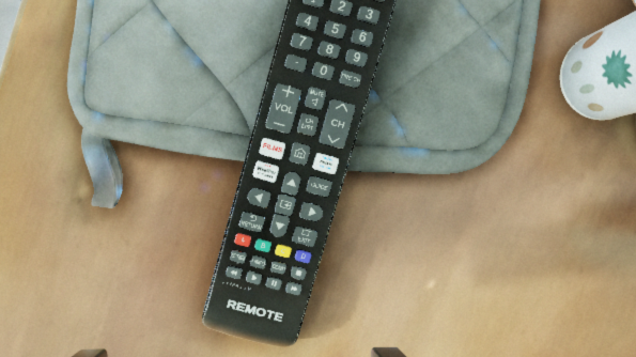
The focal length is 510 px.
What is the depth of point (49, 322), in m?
0.247
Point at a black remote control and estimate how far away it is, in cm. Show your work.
Position in the image: (304, 119)
Edges: (247, 148), (345, 177)
Size in the image = sqrt((345 - 247)^2 + (177 - 148)^2) = 102 px
True size ≈ 4.4 cm
Distance = focal length * true size / size in the image = 510 * 4.4 / 102 = 22.0 cm
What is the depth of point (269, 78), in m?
0.213
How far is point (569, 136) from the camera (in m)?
0.242
